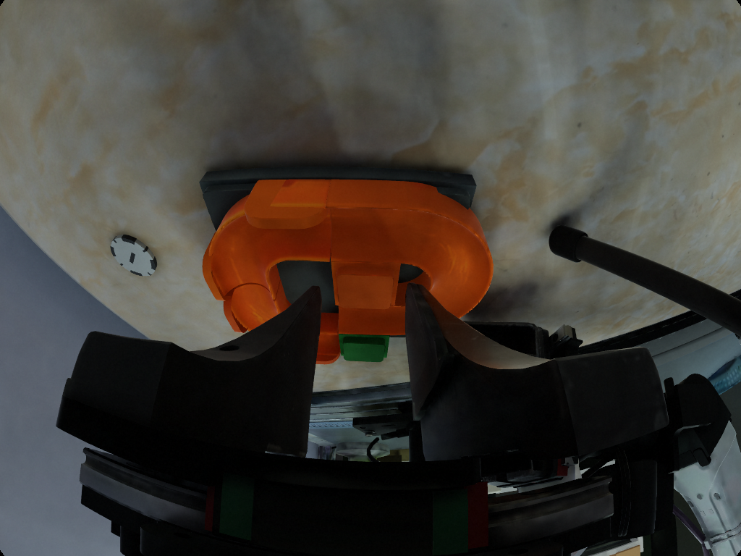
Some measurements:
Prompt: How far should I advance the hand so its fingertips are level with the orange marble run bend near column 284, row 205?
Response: 1.1 cm

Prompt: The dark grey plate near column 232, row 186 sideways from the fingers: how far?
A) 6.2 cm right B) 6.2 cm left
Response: B

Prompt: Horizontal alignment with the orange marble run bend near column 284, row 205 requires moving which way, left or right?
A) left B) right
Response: A

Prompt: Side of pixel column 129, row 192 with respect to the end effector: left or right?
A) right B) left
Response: B

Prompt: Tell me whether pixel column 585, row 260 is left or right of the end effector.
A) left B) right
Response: B

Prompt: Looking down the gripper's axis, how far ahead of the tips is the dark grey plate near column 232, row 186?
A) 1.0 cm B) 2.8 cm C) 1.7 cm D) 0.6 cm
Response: B

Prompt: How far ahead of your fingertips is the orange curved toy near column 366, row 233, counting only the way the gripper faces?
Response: 1.7 cm

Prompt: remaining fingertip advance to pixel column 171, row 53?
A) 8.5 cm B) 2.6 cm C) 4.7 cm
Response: C

